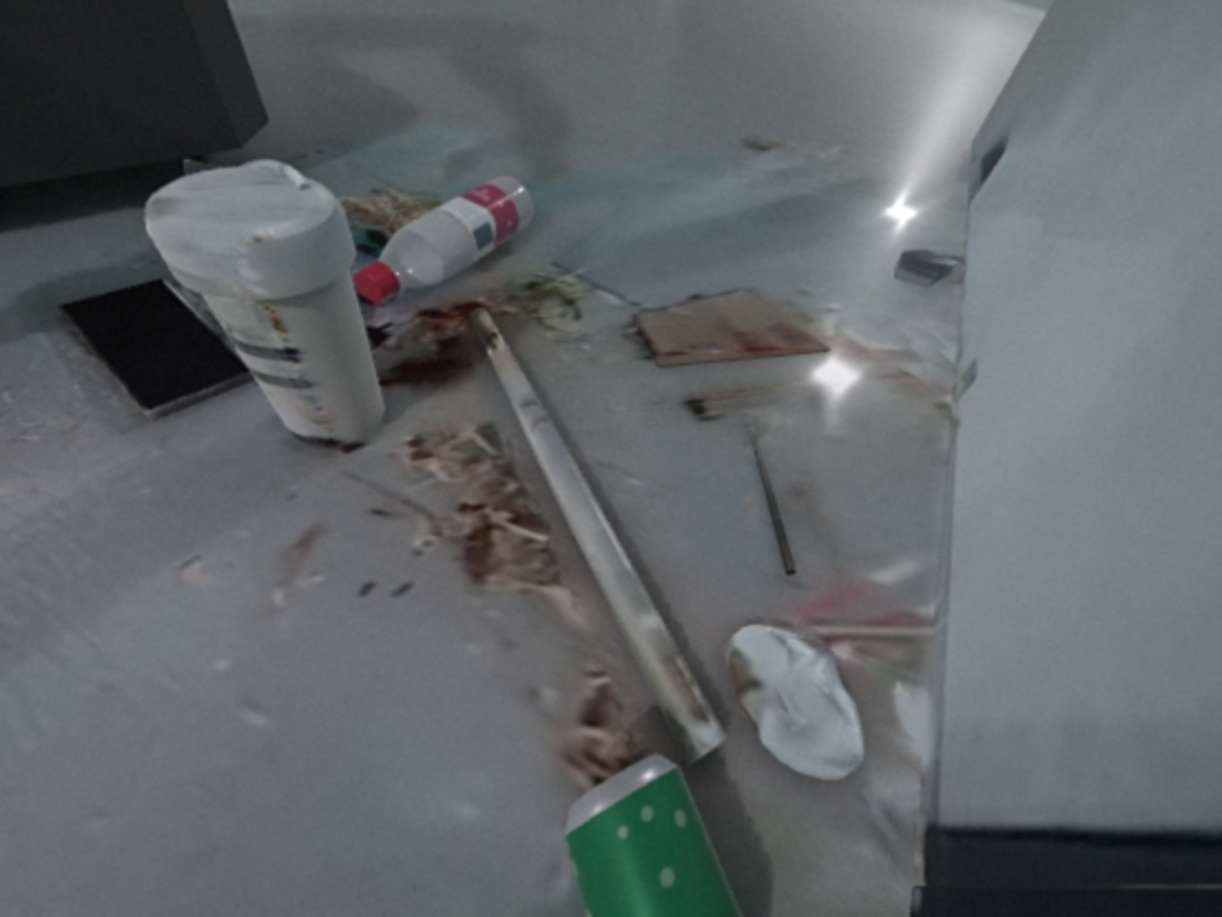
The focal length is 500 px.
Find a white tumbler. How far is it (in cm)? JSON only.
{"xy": [299, 355], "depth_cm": 32.1}
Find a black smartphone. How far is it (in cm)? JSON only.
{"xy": [156, 339], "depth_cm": 41.7}
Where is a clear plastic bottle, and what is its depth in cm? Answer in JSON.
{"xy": [472, 235], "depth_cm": 54.6}
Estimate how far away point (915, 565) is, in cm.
42.1
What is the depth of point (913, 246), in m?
0.863
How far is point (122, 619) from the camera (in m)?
0.292
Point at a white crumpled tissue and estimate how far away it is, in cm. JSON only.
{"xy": [784, 712], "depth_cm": 29.8}
